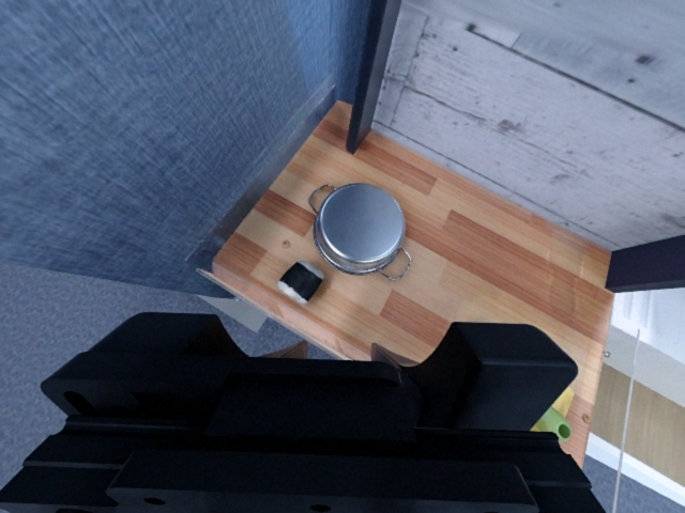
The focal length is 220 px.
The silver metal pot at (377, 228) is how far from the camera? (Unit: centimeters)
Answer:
roughly 20.8 centimeters
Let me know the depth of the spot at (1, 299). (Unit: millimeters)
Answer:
roughly 726 millimeters
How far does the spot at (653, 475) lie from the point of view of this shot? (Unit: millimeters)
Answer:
roughly 298 millimeters
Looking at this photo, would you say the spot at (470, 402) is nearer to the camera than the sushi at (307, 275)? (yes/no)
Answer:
yes
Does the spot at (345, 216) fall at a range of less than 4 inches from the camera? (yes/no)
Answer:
no
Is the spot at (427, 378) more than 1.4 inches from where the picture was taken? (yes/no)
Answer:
yes
